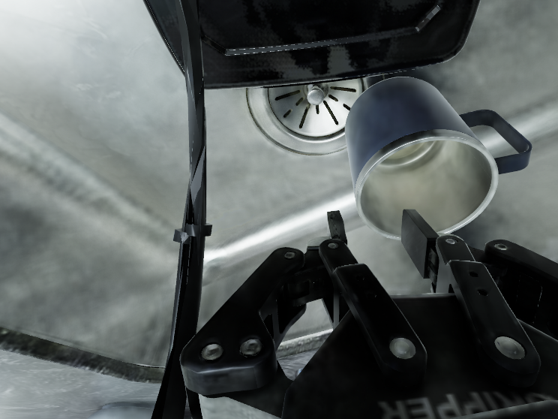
The z-distance from the camera to the spot at pixel (63, 158) is 30.2 centimeters.
Seen from the camera, the blue mug seen at (415, 158) lies at a depth of 25.0 centimeters.
Looking through the camera, the spot at pixel (58, 384) is about 33.0 centimeters away.
Of the spot at pixel (251, 170) and the spot at pixel (170, 275), the one sitting further away is the spot at pixel (170, 275).
Of the spot at pixel (359, 339) and the spot at pixel (15, 393), the one in front from the camera's view is the spot at pixel (359, 339).
Measured from the camera, the spot at pixel (265, 387) is 8.1 centimeters away.
